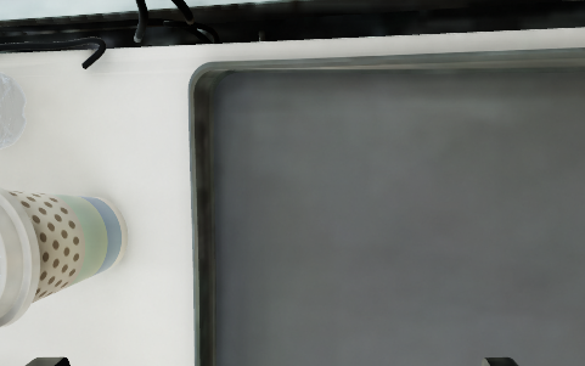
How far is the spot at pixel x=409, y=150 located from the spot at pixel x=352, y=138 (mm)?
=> About 39 mm.
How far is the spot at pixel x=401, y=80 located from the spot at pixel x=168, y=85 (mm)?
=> About 176 mm.
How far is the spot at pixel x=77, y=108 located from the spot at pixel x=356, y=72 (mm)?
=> About 228 mm.
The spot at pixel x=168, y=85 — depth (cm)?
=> Maybe 56.0 cm.
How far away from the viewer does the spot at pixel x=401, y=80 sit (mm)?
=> The camera is 484 mm from the spot at pixel x=401, y=80.
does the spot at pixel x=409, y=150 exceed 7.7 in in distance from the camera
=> Yes
